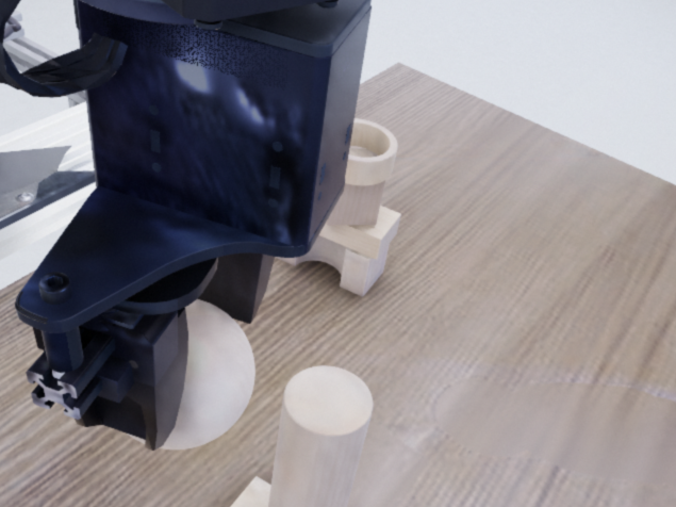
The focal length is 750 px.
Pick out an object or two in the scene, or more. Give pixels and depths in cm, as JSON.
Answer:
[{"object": "cylinder", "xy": [318, 461], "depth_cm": 24.2}]

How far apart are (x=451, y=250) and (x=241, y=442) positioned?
8.07 inches

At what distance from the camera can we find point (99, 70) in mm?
130

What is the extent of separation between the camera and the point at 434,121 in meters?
0.621

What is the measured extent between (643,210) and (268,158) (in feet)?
1.608

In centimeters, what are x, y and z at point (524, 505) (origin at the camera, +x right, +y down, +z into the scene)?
(8.8, 12.0, 34.5)

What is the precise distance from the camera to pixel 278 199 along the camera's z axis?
0.143 m

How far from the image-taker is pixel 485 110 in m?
0.650

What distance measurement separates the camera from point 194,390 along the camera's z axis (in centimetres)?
19.1

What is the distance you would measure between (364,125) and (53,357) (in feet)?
0.980

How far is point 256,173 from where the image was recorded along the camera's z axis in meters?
0.141

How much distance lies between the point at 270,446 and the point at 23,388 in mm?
121

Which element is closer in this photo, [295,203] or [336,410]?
[295,203]

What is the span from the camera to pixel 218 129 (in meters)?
0.138

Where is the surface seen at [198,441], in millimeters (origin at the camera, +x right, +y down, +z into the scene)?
(-37, 51, 200)

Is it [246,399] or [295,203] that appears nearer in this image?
[295,203]

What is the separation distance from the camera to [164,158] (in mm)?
146

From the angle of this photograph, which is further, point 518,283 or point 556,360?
point 518,283
